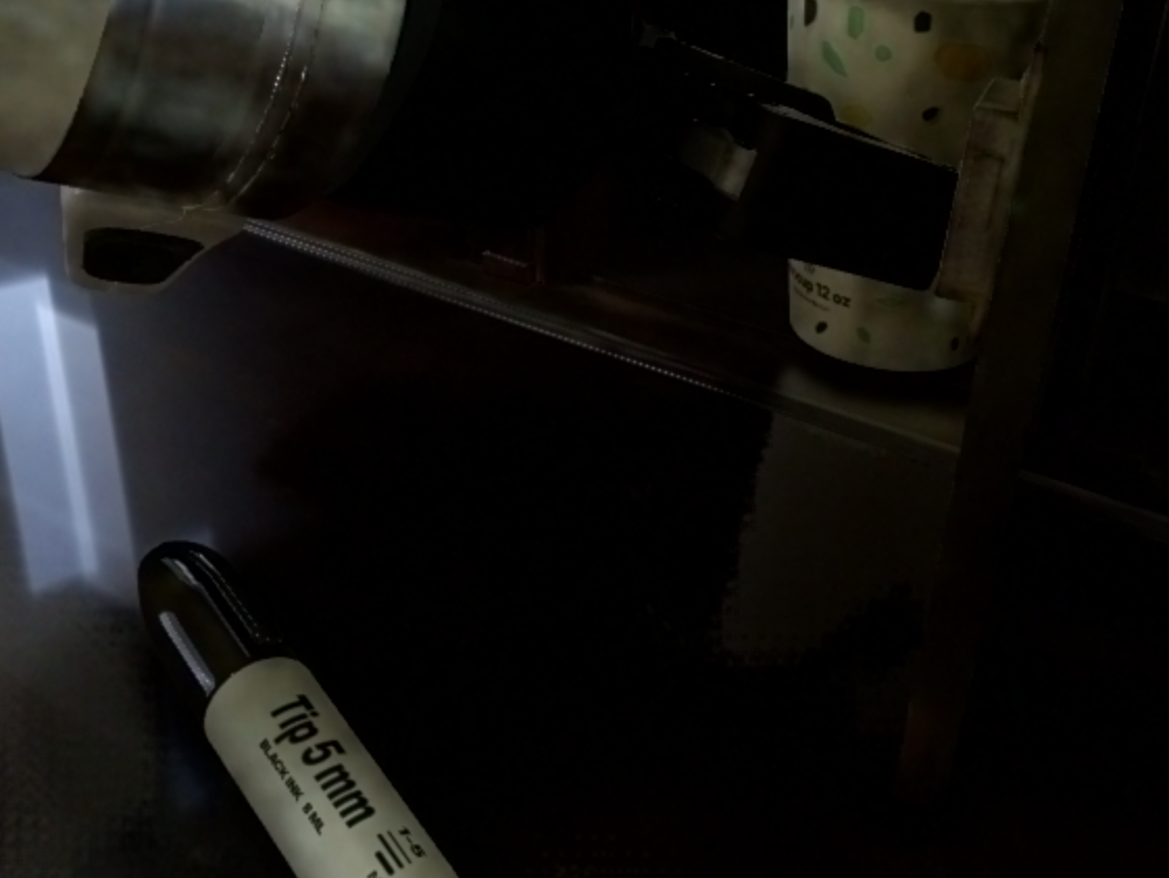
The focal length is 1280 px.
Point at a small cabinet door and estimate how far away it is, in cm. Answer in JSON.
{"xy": [1053, 138], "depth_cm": 17.1}
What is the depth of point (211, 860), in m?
0.212
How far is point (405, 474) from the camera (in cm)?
32.2
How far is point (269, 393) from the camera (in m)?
0.355
